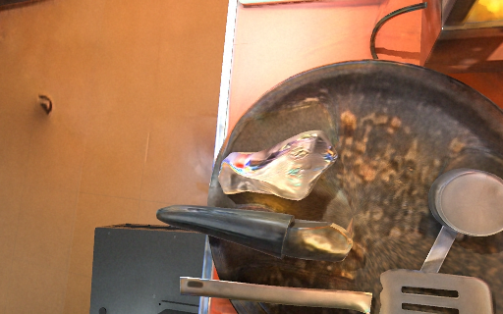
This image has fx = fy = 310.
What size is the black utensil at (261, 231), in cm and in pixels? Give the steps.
Physical size ≈ 22.3 cm
Edge pixels: (156, 211), (350, 249)
Apparent size = √((350 - 156)² + (249 - 211)²) = 198 px
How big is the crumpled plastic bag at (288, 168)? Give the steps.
Physical size ≈ 14.1 cm
Edge pixels: (222, 188), (337, 155)
Apparent size = √((337 - 222)² + (188 - 155)²) = 120 px
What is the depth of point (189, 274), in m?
0.87
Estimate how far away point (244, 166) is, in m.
0.31
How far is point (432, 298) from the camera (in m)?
0.31
